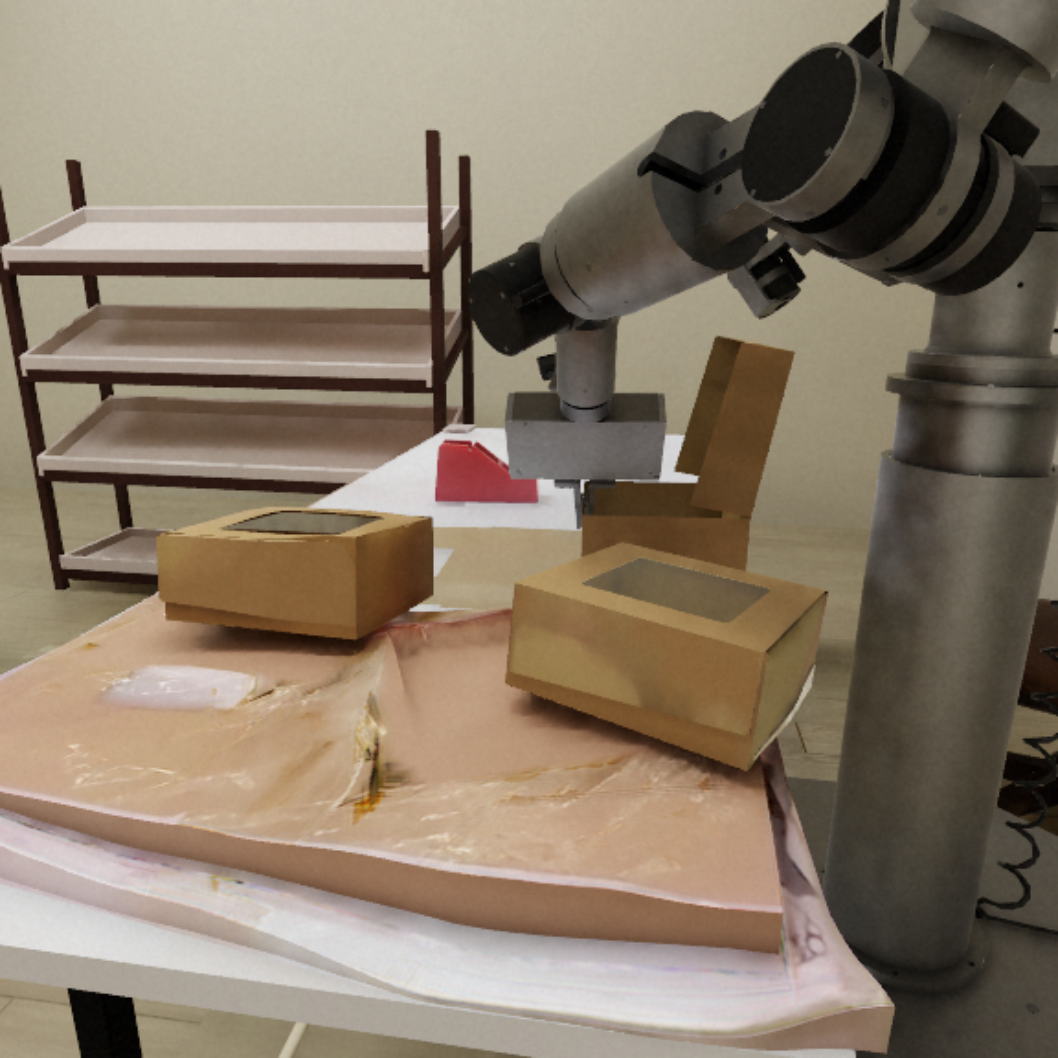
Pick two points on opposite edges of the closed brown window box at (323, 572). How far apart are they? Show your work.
Physical size ≈ 21.7 cm
Opposite edges: (158, 565), (433, 577)
Apparent size = √((433 - 158)² + (577 - 565)²) = 275 px
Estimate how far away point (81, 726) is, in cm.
48.0
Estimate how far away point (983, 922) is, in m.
0.912
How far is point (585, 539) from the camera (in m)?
0.751
